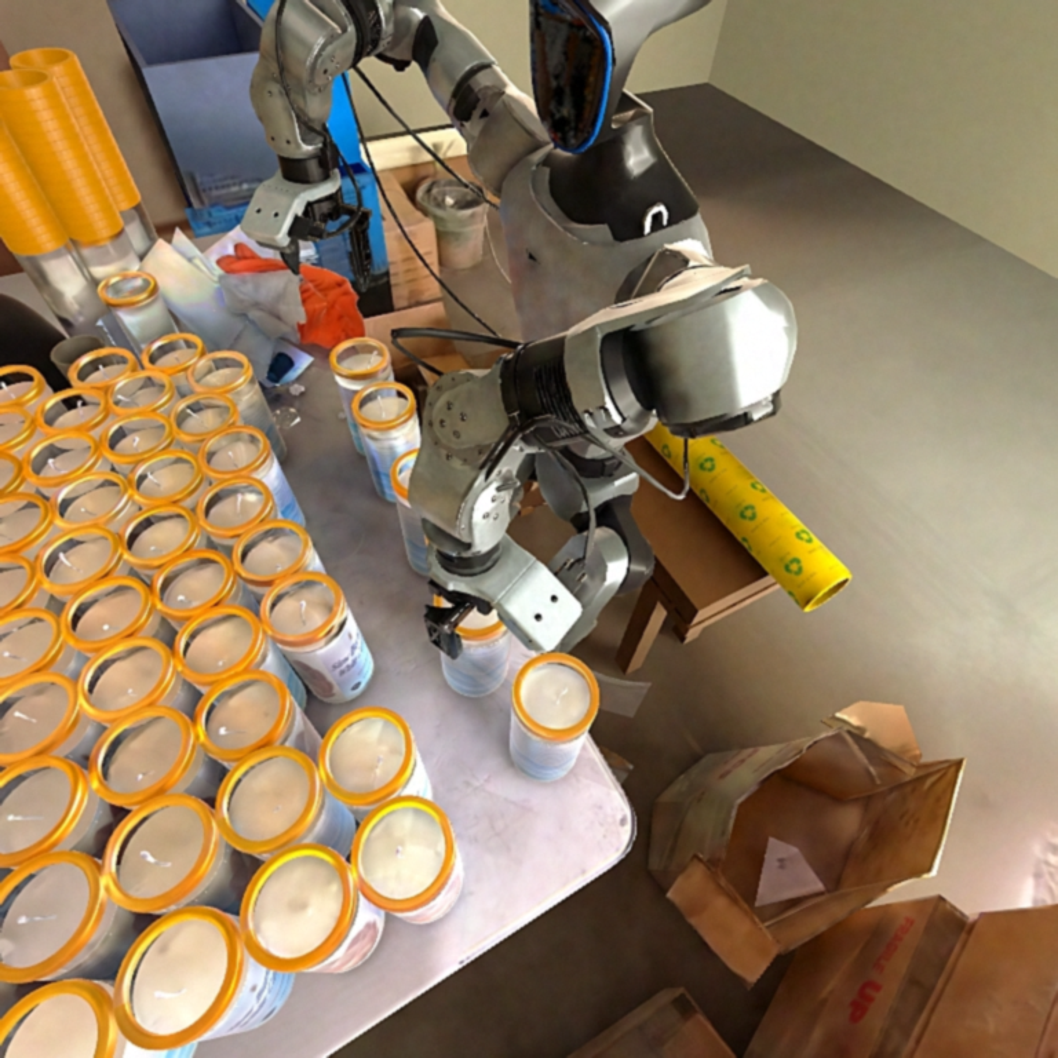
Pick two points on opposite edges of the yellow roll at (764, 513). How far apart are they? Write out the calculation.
True span ≈ 9.4 cm
Edge pixels: (739, 539), (779, 500)
Span in pixels = √((779 − 739)² + (539 − 500)²) = 56 px
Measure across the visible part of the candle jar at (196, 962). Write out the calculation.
True span ≈ 7.9 cm
Edge pixels: (183, 907), (215, 1037)
Span in pixels = √((215 − 183)² + (1037 − 907)²) = 134 px
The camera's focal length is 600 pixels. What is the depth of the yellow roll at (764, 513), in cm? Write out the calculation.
Depth = focal length × true span ÷ span in pixels = 600 × 9.4 ÷ 56 = 100.7 cm
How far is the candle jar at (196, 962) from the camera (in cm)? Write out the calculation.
Depth = focal length × true span ÷ span in pixels = 600 × 7.9 ÷ 134 = 35.4 cm
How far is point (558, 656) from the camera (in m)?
0.489
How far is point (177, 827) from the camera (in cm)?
42.3
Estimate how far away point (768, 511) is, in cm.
101.3
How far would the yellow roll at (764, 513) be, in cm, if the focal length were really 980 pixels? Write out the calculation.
Depth = focal length × true span ÷ span in pixels = 980 × 9.4 ÷ 56 = 164.5 cm
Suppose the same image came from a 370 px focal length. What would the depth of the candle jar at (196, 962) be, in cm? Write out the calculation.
Depth = focal length × true span ÷ span in pixels = 370 × 7.9 ÷ 134 = 21.8 cm
